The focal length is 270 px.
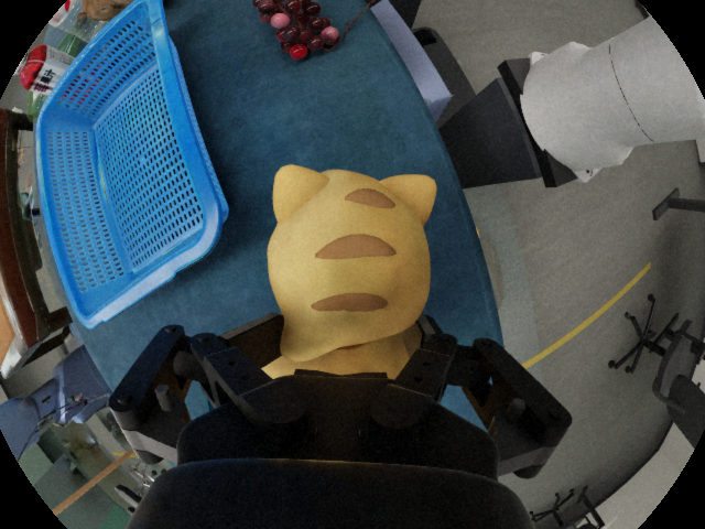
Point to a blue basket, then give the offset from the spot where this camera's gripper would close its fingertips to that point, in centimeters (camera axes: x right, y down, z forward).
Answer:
[144,276], offset (-17.7, -2.1, 3.5)

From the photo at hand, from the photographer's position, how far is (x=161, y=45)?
144mm

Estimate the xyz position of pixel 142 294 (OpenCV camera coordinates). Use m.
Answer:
(-0.190, 0.027, 0.190)

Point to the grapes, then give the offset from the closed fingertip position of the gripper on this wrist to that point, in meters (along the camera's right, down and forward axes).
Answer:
[304,34], offset (-0.046, -0.278, 0.060)

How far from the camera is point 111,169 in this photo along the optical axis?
258 millimetres

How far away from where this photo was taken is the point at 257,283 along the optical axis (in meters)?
0.298

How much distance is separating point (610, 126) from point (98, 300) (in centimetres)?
59.3

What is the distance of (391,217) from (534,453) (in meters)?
0.098

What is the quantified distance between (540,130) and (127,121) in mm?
538

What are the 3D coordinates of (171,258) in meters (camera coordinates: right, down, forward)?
(-0.147, -0.005, 0.183)

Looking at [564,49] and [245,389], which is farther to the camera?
[564,49]

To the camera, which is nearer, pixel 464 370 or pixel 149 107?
pixel 464 370

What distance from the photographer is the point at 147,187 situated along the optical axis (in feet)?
0.872

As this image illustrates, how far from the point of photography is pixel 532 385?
6.9 centimetres

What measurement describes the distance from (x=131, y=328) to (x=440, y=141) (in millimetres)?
507

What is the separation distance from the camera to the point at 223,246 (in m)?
0.289

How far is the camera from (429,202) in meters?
0.120

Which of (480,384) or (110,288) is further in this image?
(110,288)

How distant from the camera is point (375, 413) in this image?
5.4cm
